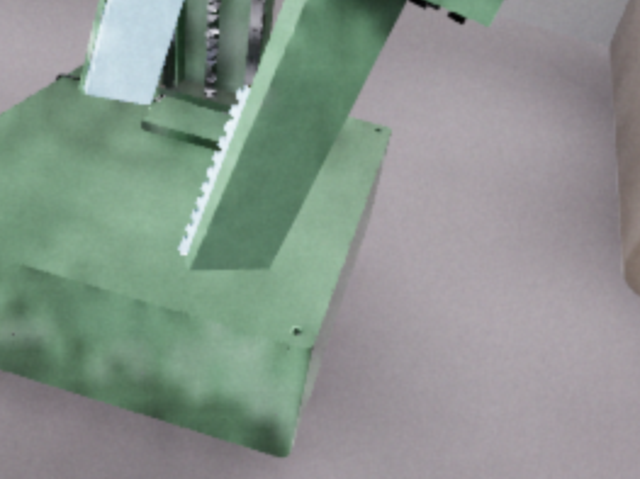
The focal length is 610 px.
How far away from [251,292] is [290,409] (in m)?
0.132

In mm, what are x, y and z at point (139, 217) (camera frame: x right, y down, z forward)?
(-208, -26, 715)

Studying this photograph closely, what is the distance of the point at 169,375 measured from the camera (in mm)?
674

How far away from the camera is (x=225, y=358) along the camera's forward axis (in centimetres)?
63.4

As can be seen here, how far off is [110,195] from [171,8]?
0.574 metres

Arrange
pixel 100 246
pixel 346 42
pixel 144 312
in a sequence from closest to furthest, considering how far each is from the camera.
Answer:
1. pixel 346 42
2. pixel 144 312
3. pixel 100 246

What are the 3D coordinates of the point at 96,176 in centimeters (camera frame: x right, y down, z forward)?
(-27.7, -7.9, 76.5)

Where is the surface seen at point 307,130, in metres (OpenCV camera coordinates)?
(-0.003, -0.025, 0.138)

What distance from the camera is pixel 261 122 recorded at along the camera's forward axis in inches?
5.11

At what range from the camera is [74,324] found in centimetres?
66.4

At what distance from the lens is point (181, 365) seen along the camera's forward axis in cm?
65.9

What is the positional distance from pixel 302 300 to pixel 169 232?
0.179 metres

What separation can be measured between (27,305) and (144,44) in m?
0.541

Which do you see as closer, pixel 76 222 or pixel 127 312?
pixel 127 312

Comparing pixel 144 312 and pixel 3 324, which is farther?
pixel 3 324

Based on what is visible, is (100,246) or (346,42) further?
(100,246)

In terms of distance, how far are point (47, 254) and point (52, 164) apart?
0.174 meters

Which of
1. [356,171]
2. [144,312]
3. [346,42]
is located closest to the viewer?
[346,42]

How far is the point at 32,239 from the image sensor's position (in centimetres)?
66.0

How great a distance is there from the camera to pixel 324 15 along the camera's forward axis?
4.72 inches

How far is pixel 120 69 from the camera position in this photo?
0.676ft

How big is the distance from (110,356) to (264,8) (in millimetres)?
458

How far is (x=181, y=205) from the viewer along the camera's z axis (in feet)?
2.444
